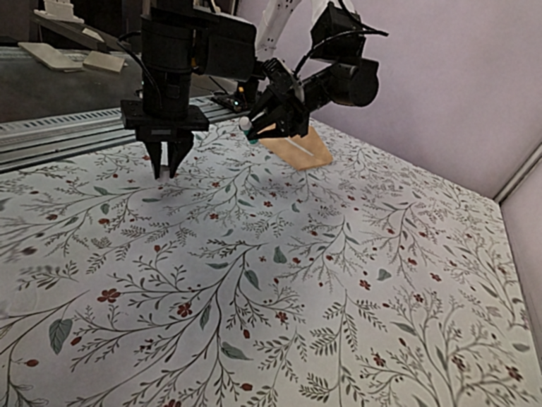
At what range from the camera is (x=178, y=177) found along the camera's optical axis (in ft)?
1.659

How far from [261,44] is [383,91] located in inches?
15.85

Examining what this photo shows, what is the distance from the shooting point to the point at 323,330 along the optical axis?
1.102 feet

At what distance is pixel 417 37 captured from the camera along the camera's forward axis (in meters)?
0.819

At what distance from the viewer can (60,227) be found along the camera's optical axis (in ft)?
1.160

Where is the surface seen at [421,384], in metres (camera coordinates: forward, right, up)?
(0.314, 0.159, -0.191)

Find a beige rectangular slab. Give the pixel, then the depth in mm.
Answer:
[93,56], 859 mm

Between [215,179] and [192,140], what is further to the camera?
[215,179]

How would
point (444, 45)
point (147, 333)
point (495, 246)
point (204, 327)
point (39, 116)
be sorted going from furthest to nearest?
point (444, 45) → point (495, 246) → point (39, 116) → point (204, 327) → point (147, 333)

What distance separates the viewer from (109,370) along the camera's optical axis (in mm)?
248

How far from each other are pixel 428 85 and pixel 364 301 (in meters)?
0.727

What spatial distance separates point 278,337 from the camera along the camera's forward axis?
31.4 cm

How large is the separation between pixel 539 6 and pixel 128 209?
97.5cm

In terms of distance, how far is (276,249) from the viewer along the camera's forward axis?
42.4 cm

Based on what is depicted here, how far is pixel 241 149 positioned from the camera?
65.9 centimetres

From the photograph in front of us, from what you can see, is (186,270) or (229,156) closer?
(186,270)

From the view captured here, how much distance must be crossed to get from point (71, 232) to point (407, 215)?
1.908 feet

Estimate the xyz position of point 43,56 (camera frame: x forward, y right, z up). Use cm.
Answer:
(75.4, -57.6, 37.3)

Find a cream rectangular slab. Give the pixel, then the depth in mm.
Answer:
[56, 58], 770 mm
